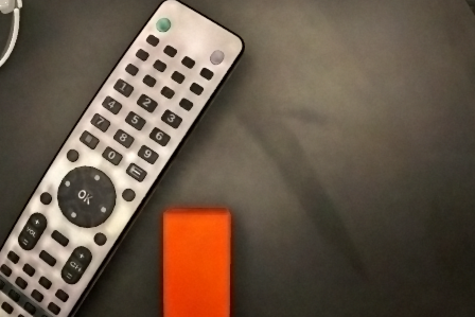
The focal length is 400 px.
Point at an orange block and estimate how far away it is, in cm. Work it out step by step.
Position in the image: (187, 305)
Edges: (163, 275), (230, 275)
Size in the image = 230 − 163 = 67 px
Physical size ≈ 2.9 cm
Depth = focal length × physical size ÷ size in the image = 400 × 2.9 ÷ 67 = 17.3 cm
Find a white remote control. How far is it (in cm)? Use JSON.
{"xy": [97, 207], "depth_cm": 17.7}
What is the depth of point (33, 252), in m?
0.17
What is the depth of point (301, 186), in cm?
20.2
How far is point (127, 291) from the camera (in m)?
0.19
